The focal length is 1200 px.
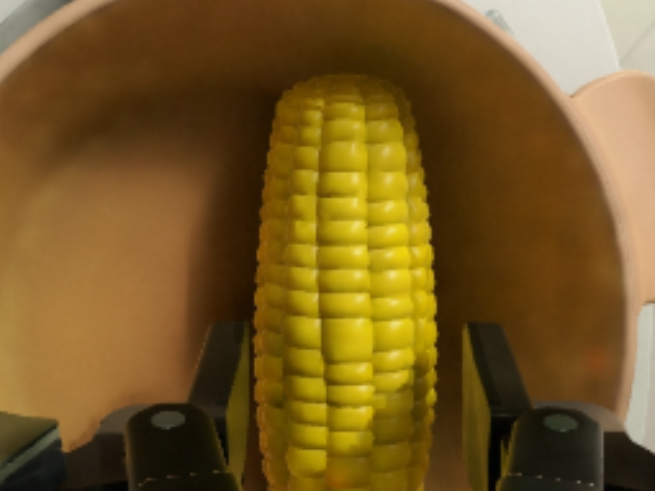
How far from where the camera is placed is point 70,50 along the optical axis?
0.189 meters

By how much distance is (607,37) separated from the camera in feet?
0.918

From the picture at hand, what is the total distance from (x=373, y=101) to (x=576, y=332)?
0.054 metres

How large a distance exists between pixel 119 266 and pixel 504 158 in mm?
73

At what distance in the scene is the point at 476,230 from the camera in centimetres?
23.0

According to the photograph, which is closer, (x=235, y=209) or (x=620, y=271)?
(x=620, y=271)

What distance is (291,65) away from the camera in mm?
220

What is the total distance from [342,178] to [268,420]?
44mm

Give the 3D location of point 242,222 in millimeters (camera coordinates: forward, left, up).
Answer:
(226, 16, 4)

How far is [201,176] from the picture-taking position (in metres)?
0.223

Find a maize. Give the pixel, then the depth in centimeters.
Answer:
[360, 204], 20.1 centimeters

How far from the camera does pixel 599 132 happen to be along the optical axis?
195 mm

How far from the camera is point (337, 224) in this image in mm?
201

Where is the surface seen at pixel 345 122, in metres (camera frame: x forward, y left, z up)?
(0.201, -0.003, 0.021)

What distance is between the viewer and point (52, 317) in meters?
0.218

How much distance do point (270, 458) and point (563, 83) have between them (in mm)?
119
